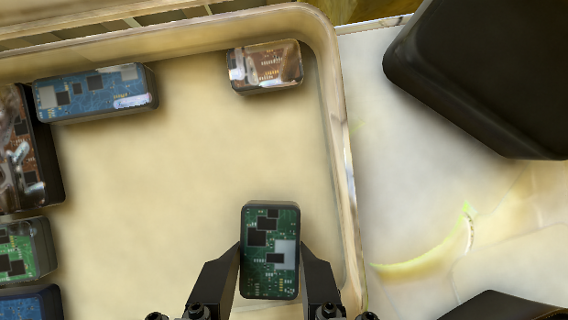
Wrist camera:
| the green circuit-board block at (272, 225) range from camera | 5.7 inches |
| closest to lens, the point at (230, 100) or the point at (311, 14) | the point at (311, 14) |
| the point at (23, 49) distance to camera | 5.8 inches |
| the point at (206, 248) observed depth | 7.2 inches |
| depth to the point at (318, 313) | 3.6 inches |
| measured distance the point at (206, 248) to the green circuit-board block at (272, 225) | 2.6 inches |
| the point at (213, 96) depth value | 7.1 inches |
